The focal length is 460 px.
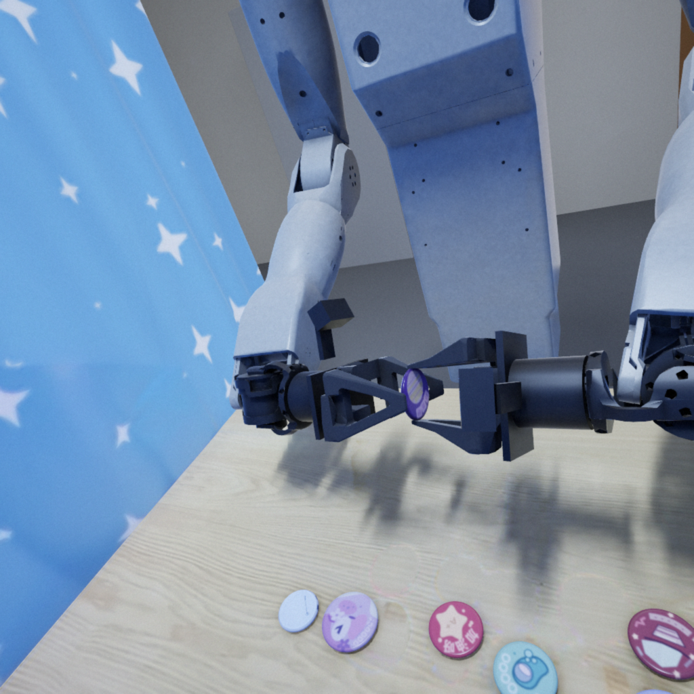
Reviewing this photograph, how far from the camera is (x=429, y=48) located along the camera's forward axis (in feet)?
1.556

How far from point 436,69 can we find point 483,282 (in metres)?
0.282

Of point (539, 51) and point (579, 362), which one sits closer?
point (579, 362)

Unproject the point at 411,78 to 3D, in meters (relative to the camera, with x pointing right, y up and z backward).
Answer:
(0.070, 0.290, -0.501)

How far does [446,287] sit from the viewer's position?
687 mm

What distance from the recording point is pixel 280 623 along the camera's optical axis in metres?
0.483

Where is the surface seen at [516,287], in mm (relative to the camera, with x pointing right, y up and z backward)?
(236, 83, -645)

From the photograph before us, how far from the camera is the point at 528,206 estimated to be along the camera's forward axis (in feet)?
1.900

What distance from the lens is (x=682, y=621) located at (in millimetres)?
376

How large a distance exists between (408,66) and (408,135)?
96 millimetres

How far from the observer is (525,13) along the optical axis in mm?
472

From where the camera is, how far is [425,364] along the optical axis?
420 millimetres

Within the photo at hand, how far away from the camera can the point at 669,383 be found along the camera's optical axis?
0.295 metres

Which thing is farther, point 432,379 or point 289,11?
point 289,11

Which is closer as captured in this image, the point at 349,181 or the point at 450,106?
the point at 450,106

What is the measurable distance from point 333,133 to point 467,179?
287 mm

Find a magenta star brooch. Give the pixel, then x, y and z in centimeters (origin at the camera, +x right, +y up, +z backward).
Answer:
(455, 625), at (9.9, -25.6, -42.6)

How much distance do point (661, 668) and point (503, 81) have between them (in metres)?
0.549
